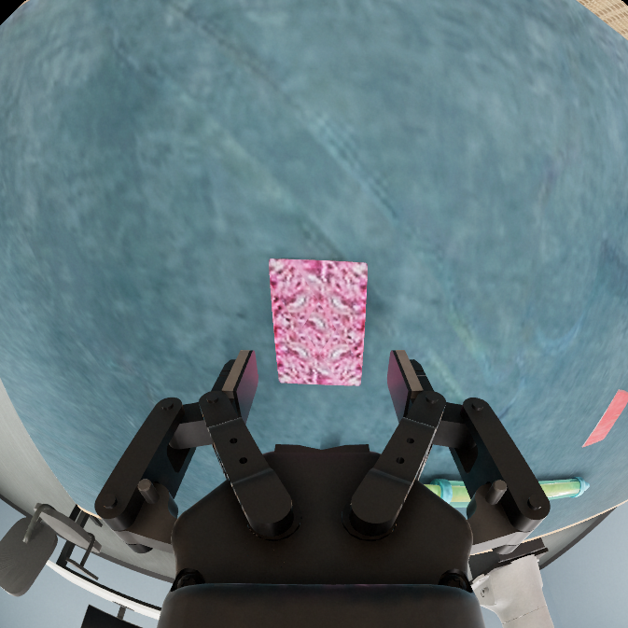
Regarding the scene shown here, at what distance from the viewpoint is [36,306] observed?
19.1 centimetres

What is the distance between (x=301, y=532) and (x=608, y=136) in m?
0.293

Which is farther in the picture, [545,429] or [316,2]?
[545,429]

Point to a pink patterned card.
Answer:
(314, 300)

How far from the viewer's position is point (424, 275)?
6.85 inches

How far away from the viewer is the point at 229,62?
126 millimetres

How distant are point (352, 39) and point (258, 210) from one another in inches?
4.51

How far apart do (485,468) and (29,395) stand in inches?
16.84

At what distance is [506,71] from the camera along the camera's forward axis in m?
0.116

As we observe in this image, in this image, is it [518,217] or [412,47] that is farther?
[518,217]

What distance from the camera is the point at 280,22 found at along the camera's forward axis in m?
0.115

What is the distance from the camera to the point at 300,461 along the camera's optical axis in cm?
8.6

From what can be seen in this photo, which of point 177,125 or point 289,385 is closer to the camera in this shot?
point 177,125

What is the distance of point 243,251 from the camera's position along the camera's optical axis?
17.2cm

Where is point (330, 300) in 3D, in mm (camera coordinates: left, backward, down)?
(-10, -181, -8)

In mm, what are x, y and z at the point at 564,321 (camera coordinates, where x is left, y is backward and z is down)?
(-195, -181, 4)

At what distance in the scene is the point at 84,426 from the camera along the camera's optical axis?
0.816 ft

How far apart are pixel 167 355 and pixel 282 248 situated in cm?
11.6
